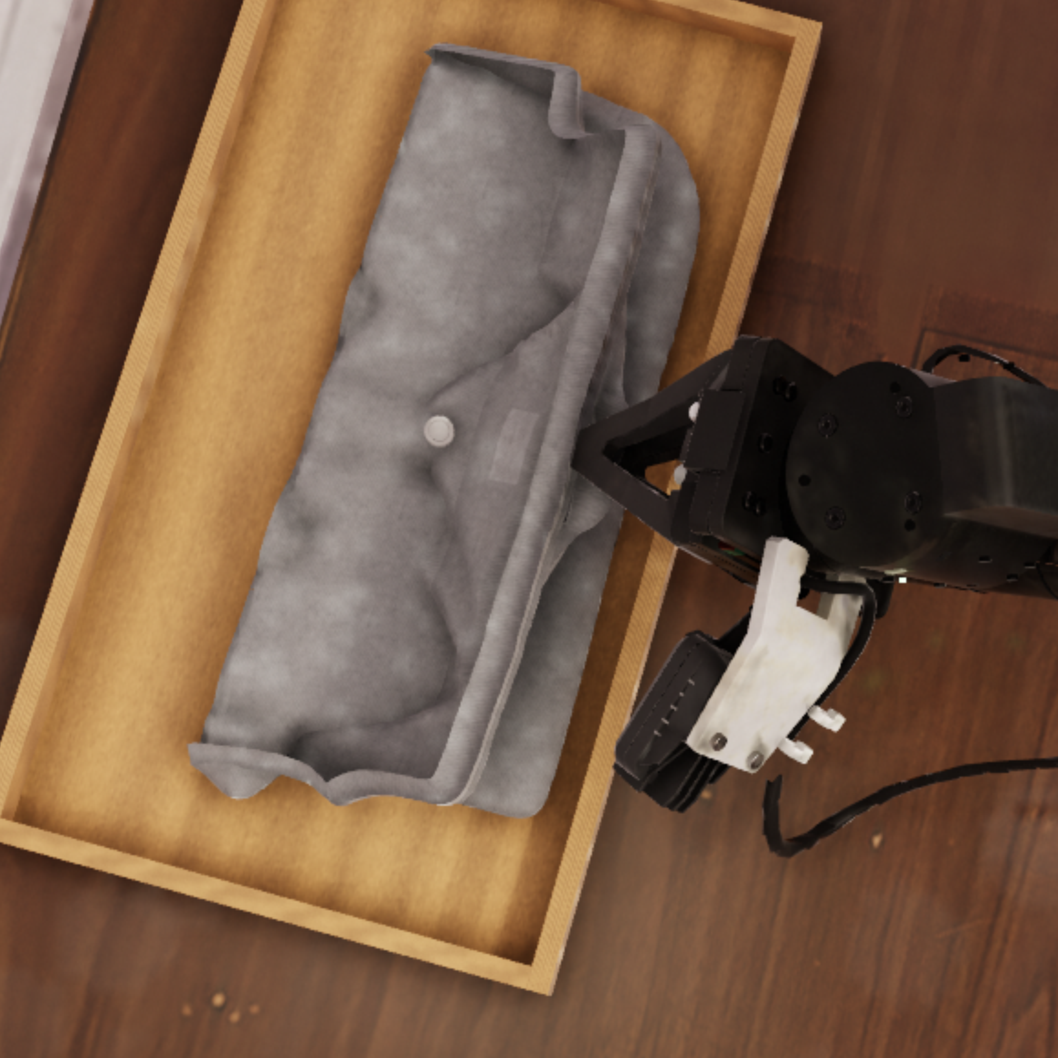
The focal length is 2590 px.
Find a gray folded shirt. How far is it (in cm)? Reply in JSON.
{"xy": [362, 689], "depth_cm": 91.2}
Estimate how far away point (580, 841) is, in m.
0.908
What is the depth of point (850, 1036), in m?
0.921
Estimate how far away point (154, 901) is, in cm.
92.7
